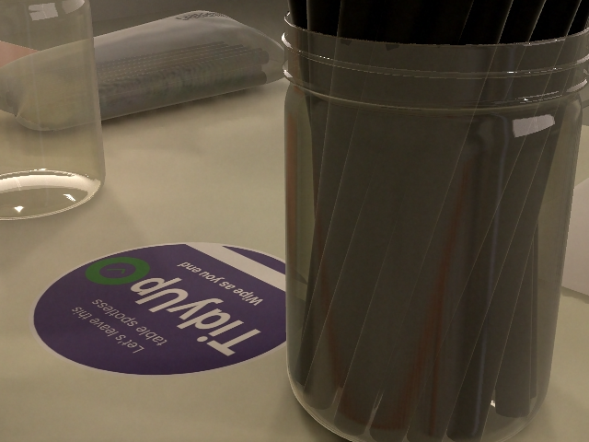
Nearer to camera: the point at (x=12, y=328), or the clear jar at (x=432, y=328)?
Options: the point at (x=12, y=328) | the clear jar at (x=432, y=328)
the clear jar at (x=432, y=328)
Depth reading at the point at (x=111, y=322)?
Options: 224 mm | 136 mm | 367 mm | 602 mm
367 mm
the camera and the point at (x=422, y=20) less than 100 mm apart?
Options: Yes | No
No
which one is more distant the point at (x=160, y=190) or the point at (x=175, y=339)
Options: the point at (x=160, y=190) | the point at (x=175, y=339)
the point at (x=160, y=190)
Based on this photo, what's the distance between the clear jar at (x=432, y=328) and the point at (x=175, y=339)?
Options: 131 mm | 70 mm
131 mm
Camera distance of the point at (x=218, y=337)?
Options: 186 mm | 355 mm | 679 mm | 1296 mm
355 mm
